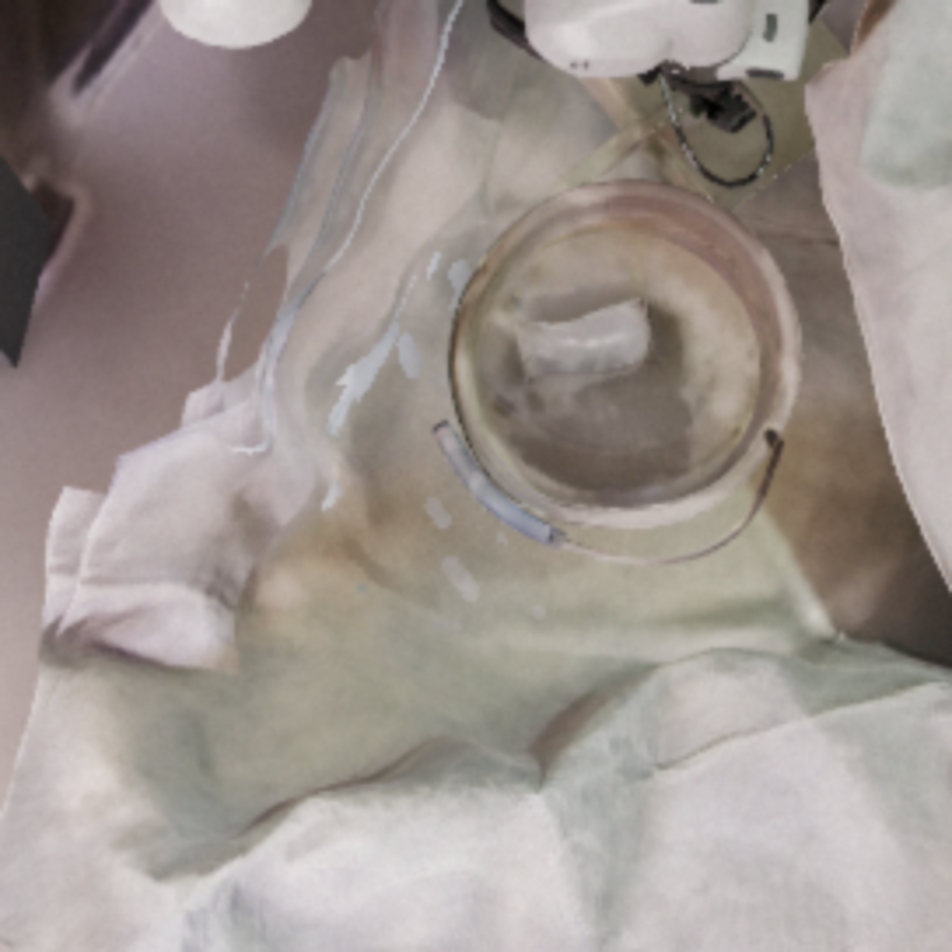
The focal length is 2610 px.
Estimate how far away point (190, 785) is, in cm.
208.4
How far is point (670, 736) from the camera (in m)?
2.13
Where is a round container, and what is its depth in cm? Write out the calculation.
Position in the image: (558, 428)
Opposite edges: (451, 327), (790, 411)
Size in the image = sqrt((790 - 451)**2 + (411 - 327)**2) = 349 px
Physical size ~ 28.5 cm
Distance from the camera = focal length * physical size / size in the image = 2610 * 28.5 / 349 = 213.1 cm
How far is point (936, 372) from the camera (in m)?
2.02
